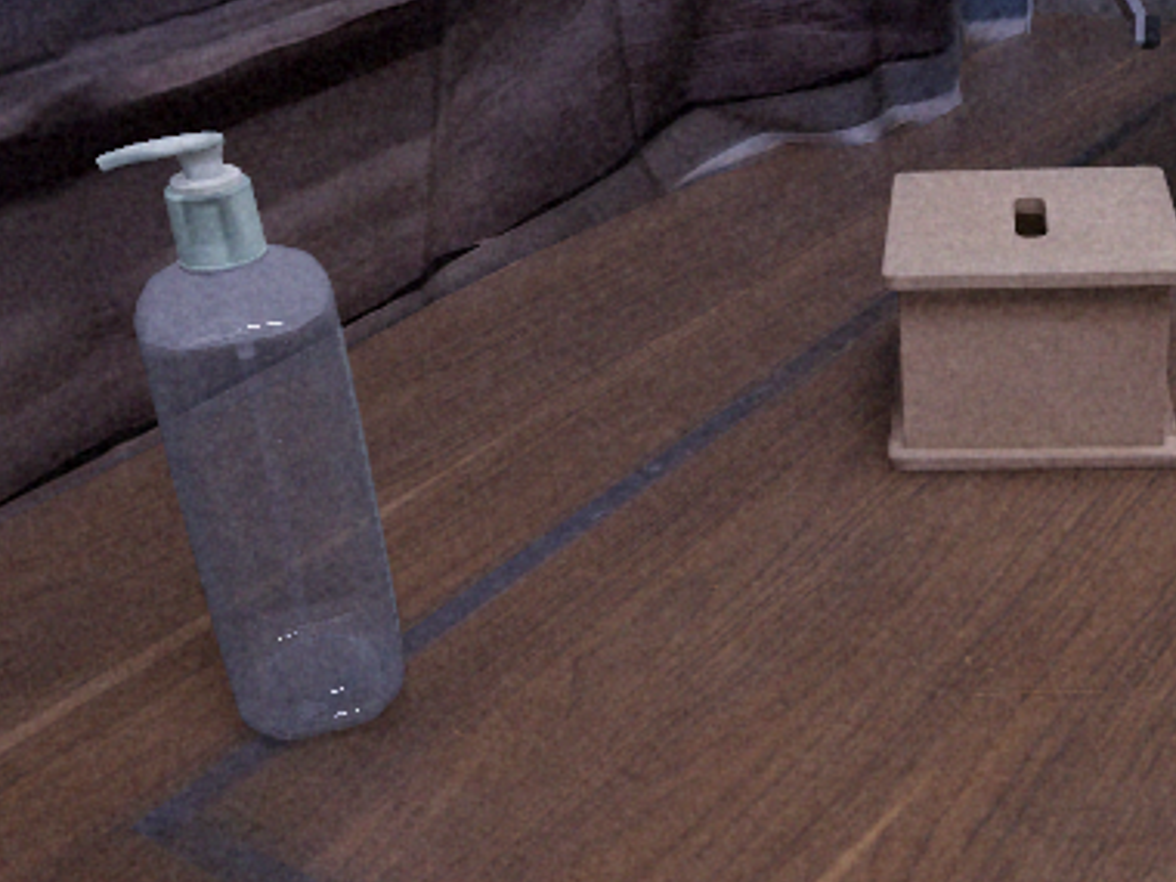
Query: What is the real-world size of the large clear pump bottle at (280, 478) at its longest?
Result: around 7.6 in
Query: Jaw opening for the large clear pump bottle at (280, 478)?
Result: around 2.8 in
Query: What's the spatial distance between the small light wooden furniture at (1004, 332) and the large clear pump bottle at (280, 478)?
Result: around 14.2 in
